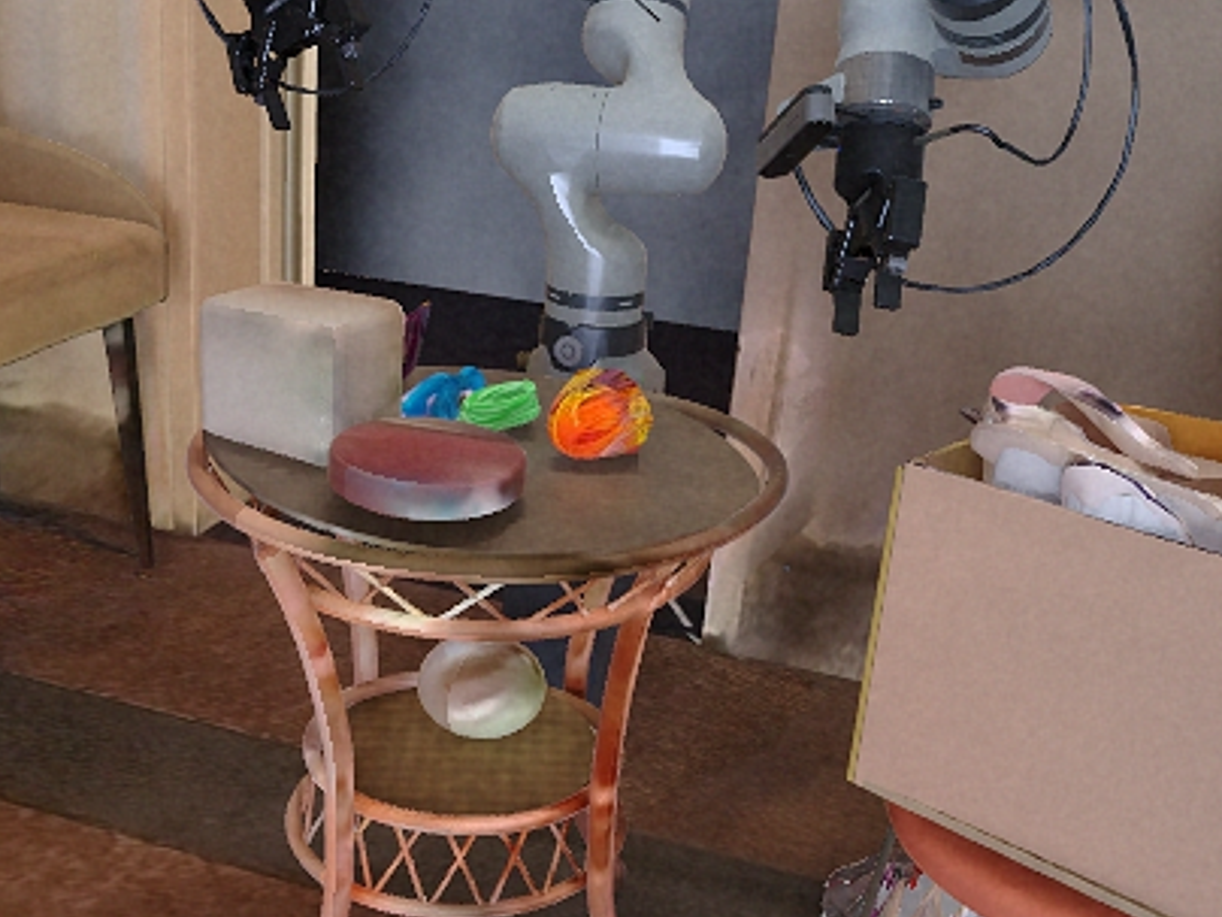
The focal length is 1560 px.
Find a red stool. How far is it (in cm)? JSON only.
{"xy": [963, 879], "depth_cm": 92.3}
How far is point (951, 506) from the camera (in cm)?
89.6
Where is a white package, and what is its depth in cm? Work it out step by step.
Pixel: (1111, 497)
Edge pixels: (1062, 479), (1173, 512)
Size in the image = √((1173 - 1062)² + (512 - 479)²) = 116 px
True size ≈ 5.9 cm
Depth = focal length · true size / size in the image = 1560 · 5.9 / 116 = 79.3 cm
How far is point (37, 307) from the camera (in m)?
1.867
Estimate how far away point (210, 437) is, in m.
1.208
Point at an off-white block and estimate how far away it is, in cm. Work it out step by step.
Pixel: (276, 400)
Edge pixels: (199, 370), (401, 376)
Size in the image = √((401 - 199)² + (376 - 370)²) = 202 px
True size ≈ 15.5 cm
Depth = focal length · true size / size in the image = 1560 · 15.5 / 202 = 119.7 cm
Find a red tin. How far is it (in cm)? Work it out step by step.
Pixel: (437, 482)
Edge pixels: (326, 469), (525, 469)
Size in the image = 525 - 326 = 199 px
True size ≈ 14.0 cm
Depth = focal length · true size / size in the image = 1560 · 14.0 / 199 = 109.7 cm
